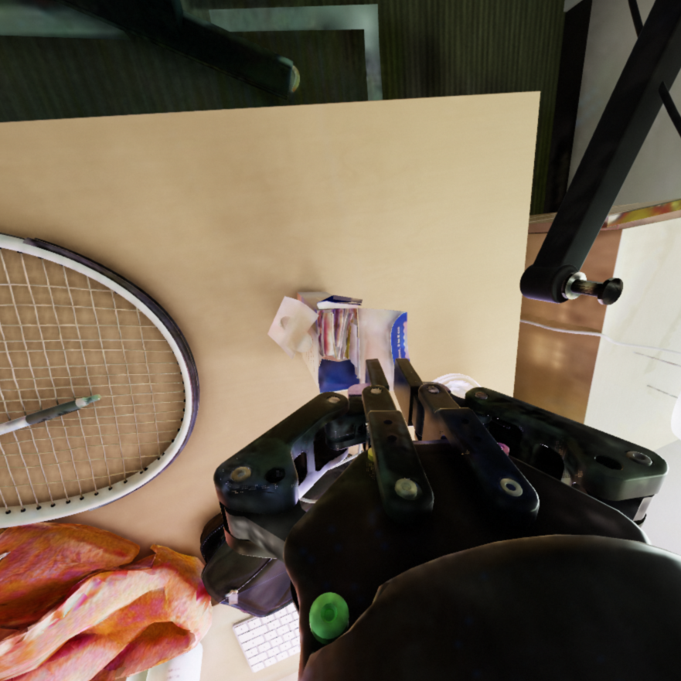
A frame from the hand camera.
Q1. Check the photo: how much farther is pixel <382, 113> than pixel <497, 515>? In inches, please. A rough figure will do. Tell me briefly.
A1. By about 9 in.

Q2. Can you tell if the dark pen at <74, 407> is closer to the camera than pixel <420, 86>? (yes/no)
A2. Yes

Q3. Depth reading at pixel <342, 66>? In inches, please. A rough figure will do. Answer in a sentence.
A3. Pixel <342, 66> sits about 37 in away.

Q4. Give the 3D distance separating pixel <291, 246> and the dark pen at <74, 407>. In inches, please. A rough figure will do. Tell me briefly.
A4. About 10 in, straight-line.

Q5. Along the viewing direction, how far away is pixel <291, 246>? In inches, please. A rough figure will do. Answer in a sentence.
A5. It's roughly 12 in from the lens.

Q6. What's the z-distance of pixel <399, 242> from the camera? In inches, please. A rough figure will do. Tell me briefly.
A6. Estimated at 13 in.

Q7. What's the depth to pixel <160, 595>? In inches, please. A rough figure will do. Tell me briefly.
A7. 12 in, roughly.

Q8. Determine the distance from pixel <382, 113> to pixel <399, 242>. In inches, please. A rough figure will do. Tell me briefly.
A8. Looks like 5 in.

